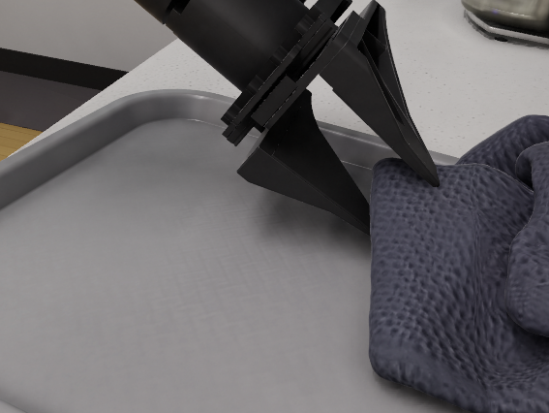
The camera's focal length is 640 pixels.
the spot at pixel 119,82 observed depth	53.7 centimeters.
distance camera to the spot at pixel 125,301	30.2 centimeters.
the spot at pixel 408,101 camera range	55.8 centimeters.
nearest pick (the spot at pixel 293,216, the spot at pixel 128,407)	The spot at pixel 128,407.
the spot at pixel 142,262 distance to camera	32.9 centimeters.
